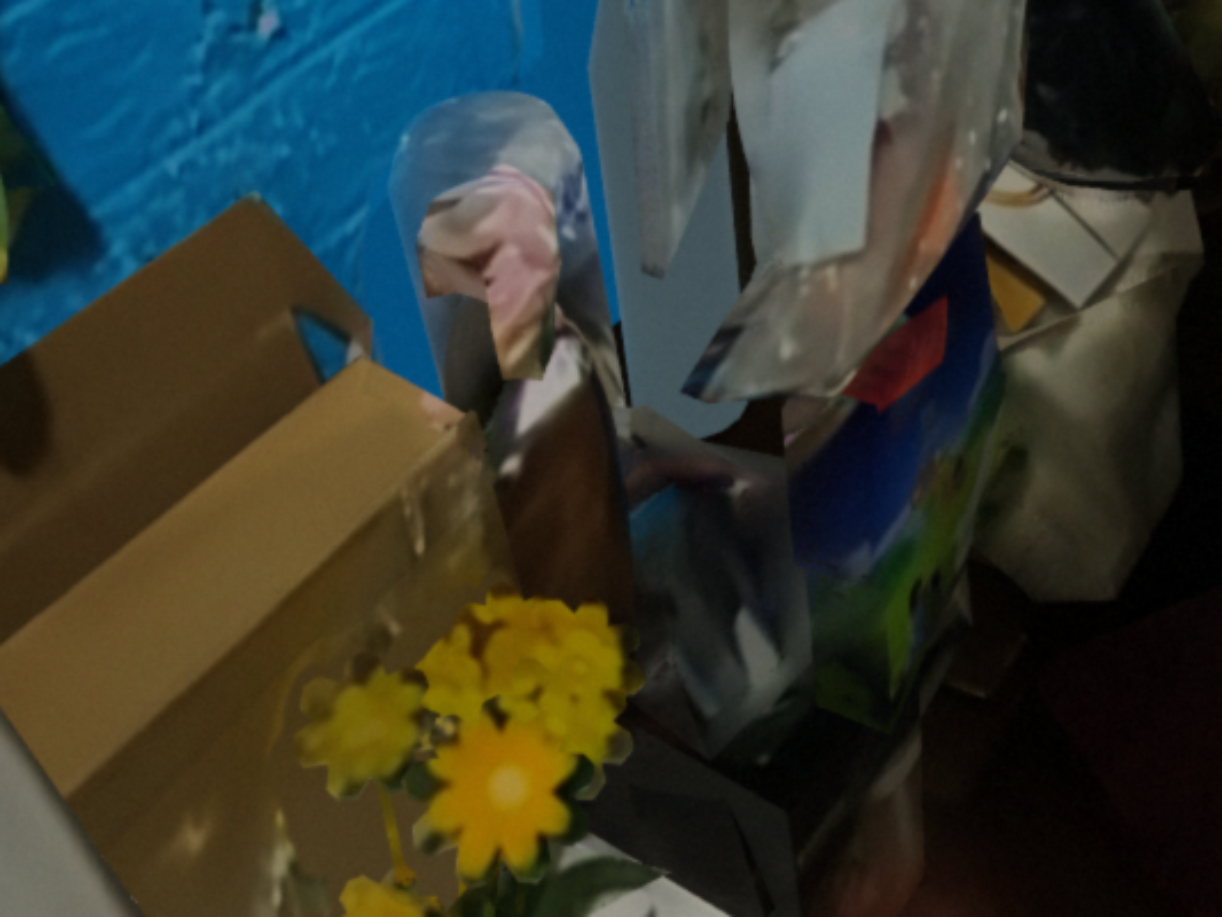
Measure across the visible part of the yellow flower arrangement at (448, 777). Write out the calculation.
Physical size ≈ 11.3 cm
Edge pixels: (328, 793), (630, 754)
Size in pixels = √((630 − 328)² + (793 − 754)²) = 305 px
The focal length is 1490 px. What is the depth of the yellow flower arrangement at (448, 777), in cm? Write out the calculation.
Depth = focal length × physical size / size in pixels = 1490 × 11.3 / 305 = 55.2 cm
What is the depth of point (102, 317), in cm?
53.7
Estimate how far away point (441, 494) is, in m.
0.57
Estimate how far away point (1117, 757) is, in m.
0.93
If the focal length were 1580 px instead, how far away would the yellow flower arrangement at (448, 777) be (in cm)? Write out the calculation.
Depth = focal length × physical size / size in pixels = 1580 × 11.3 / 305 = 58.5 cm
